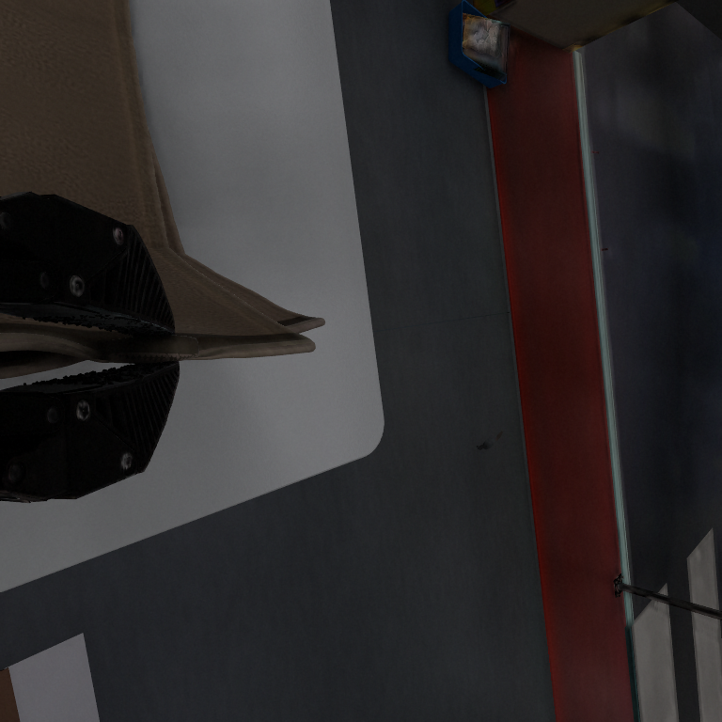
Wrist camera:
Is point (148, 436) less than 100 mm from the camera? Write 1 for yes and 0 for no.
0
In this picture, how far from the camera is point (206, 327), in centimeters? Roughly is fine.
24 cm or so.
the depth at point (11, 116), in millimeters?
Roughly 355 mm from the viewpoint.
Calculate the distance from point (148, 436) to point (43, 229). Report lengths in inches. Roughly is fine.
Somewhere around 3 in.
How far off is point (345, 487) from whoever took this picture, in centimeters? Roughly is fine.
The camera is 161 cm from point (345, 487).
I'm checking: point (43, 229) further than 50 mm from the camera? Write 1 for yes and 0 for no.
1
